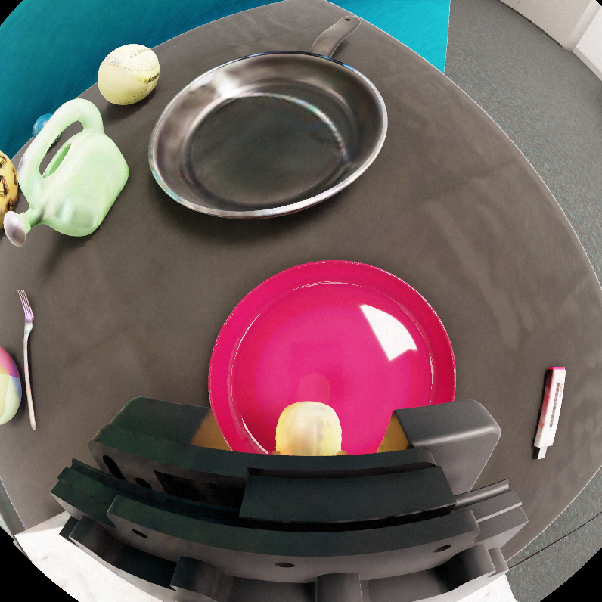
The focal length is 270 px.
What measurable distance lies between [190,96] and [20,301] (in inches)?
14.21

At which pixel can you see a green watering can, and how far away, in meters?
(75, 188), 0.187 meters

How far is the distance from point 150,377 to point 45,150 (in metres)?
0.240

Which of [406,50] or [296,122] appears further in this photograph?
[406,50]

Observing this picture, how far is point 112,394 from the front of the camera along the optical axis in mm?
217

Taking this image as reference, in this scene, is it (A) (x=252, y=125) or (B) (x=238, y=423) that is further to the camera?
(A) (x=252, y=125)

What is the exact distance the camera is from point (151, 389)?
216mm

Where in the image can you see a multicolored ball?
(15,377)

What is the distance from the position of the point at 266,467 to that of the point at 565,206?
1489mm

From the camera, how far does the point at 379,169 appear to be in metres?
0.237

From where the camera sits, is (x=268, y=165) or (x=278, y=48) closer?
(x=268, y=165)

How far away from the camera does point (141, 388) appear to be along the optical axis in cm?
21.7

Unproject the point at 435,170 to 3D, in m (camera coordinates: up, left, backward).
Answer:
(0.131, -0.138, -0.234)

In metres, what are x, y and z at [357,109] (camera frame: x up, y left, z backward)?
(0.202, -0.059, -0.237)

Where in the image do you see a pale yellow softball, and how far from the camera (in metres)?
(135, 69), 0.215 metres

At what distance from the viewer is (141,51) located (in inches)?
8.12

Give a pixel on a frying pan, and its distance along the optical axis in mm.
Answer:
(271,131), 246 mm

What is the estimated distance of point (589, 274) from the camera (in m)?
0.204

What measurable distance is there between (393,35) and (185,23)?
0.574m

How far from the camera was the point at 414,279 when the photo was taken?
0.717ft

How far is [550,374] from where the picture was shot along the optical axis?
0.187 meters
